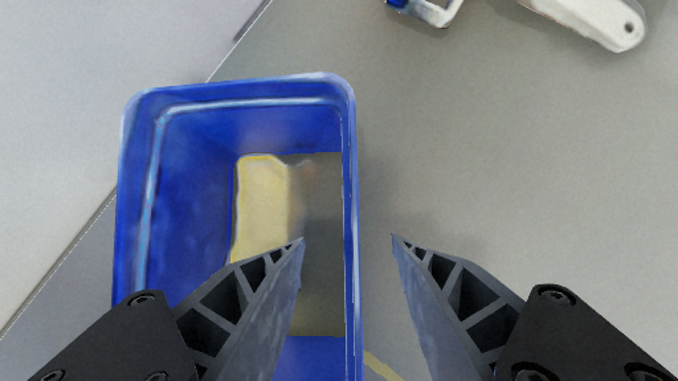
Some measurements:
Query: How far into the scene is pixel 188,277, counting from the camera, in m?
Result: I'd say 0.160 m.
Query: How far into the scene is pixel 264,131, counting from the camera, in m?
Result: I'd say 0.165 m.
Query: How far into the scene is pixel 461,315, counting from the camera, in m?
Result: I'd say 0.080 m.
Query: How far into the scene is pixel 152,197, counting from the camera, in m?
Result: I'd say 0.138 m.
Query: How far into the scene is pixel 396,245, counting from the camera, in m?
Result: I'd say 0.108 m.
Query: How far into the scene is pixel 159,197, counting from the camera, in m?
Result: I'd say 0.142 m.
